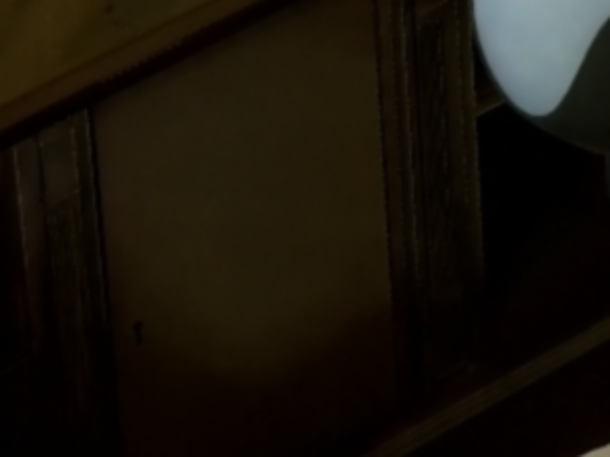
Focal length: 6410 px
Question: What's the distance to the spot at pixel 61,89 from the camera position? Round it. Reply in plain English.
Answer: It's roughly 255 centimetres from the lens.

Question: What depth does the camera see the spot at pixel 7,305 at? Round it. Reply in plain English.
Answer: Approximately 260 centimetres.

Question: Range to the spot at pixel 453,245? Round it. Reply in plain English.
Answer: I'd say 276 centimetres.

